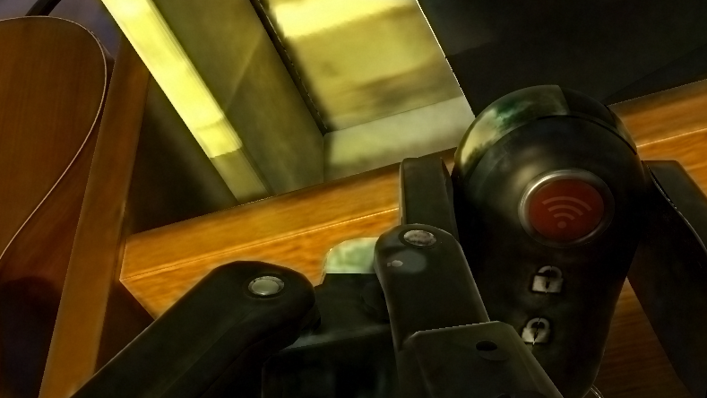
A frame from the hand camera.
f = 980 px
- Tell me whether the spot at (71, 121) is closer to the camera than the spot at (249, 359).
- no
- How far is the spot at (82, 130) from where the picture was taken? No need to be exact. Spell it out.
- seventy-three centimetres
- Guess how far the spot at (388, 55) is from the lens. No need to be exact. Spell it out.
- thirty-seven centimetres
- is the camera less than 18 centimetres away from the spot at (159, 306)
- no
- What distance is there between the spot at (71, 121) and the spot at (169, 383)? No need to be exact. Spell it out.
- sixty-seven centimetres
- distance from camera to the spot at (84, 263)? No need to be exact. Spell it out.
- twenty-eight centimetres
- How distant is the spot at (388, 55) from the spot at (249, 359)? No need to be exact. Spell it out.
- twenty-seven centimetres
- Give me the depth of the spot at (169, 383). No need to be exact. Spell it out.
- ten centimetres
